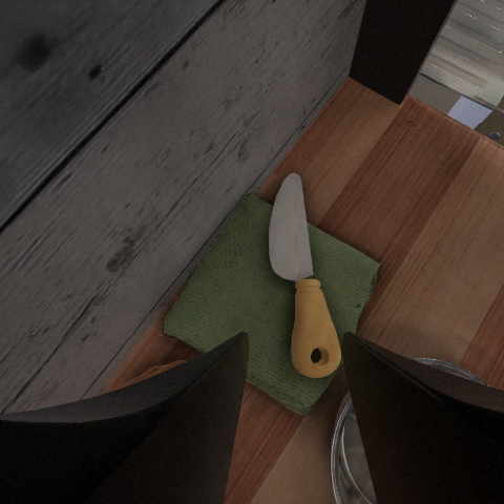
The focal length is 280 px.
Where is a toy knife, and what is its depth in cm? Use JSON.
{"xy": [286, 264], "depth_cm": 17.1}
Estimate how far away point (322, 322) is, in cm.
15.5
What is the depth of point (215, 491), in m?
0.071
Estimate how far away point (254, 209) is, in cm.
18.6
